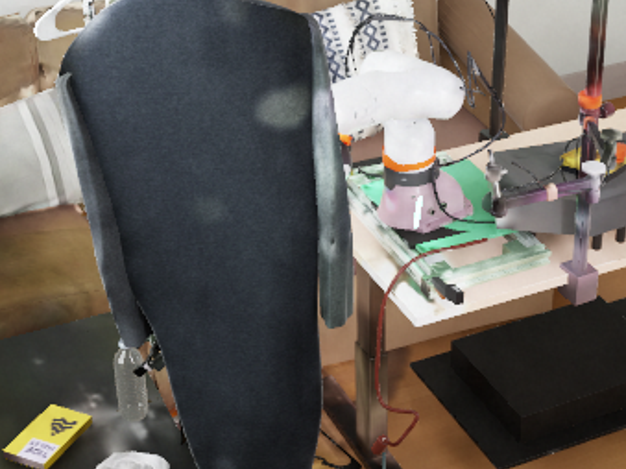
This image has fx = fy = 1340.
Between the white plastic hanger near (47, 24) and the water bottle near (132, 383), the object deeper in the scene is the water bottle.
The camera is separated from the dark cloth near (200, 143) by 2.3 meters.
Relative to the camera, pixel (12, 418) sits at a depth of 3.0 meters.
